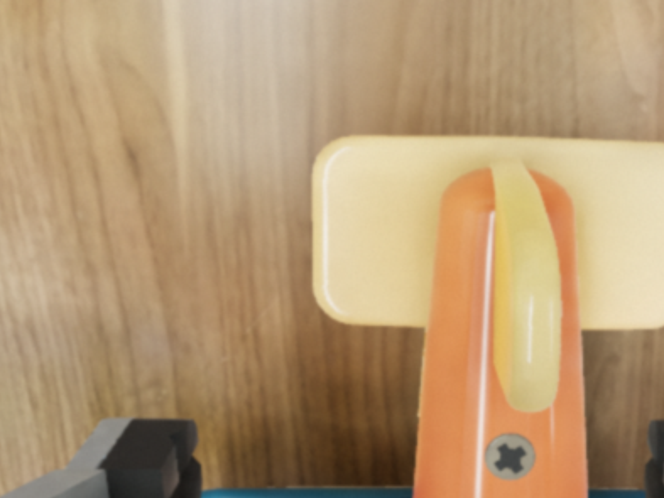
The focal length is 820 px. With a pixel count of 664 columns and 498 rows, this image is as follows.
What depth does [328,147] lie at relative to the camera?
0.237 m

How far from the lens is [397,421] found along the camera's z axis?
351 mm

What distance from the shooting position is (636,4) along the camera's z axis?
0.277m

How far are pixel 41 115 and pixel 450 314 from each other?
18.2 cm

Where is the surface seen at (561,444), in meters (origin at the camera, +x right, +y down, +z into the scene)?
(0.062, 0.053, 0.219)

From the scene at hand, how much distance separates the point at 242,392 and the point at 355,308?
12.5 cm

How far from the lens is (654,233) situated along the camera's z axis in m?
0.229

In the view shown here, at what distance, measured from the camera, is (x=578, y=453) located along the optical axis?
224 mm

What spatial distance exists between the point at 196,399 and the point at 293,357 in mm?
46

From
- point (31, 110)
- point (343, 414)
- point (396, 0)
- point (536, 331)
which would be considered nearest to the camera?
point (536, 331)

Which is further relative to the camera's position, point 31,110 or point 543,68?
point 31,110

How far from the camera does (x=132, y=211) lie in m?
0.328

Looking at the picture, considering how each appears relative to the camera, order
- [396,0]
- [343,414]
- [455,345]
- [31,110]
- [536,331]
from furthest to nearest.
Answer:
[343,414], [31,110], [396,0], [455,345], [536,331]

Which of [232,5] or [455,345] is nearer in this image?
[455,345]

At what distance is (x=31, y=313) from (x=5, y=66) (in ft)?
0.324

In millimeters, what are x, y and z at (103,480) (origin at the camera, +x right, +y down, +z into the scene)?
(-33, 34, 128)

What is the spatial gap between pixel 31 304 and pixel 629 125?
0.245m

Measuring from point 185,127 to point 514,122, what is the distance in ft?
0.402

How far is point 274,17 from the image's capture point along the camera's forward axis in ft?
0.964

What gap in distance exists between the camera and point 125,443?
135 mm

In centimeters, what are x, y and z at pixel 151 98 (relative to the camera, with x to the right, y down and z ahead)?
(-6.5, -5.5, 31.0)

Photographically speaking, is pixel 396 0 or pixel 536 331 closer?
pixel 536 331

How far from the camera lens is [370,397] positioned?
34.8 centimetres
